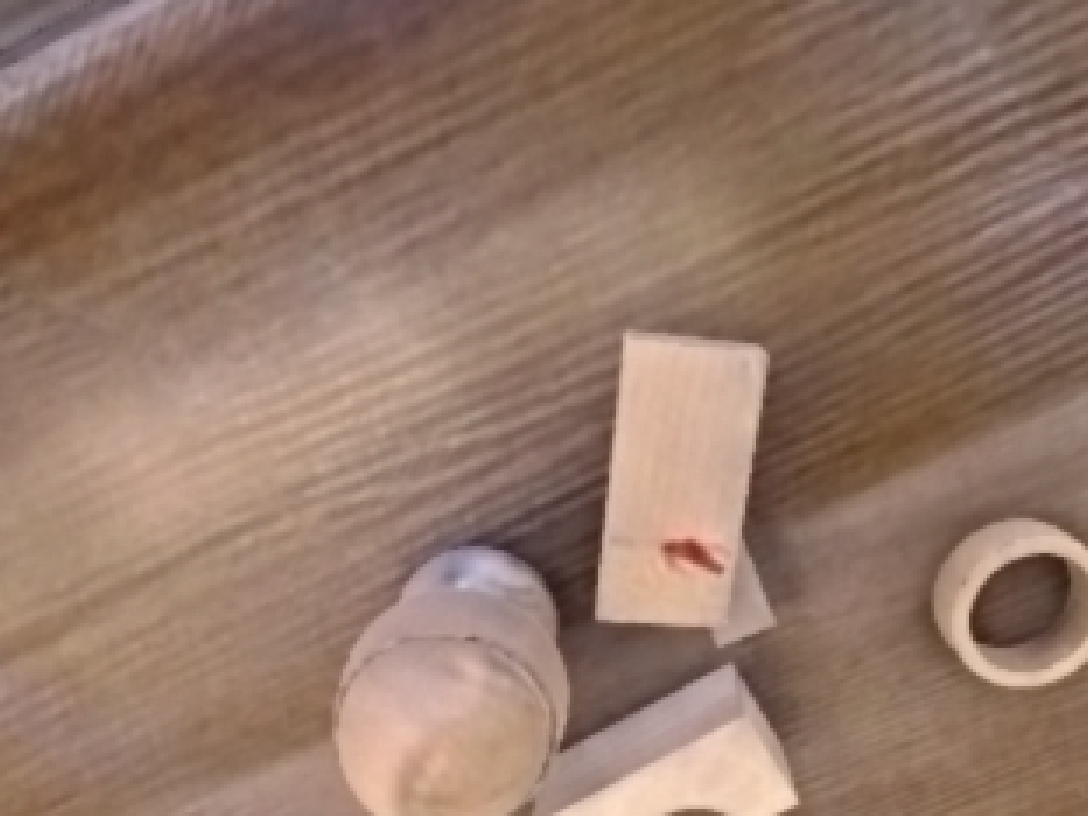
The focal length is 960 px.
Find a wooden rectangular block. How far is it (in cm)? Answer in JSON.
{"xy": [648, 530], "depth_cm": 20.2}
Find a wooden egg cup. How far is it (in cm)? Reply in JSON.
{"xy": [463, 579], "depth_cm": 24.0}
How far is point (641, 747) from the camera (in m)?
0.246
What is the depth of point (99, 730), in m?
0.262
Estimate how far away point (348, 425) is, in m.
0.238
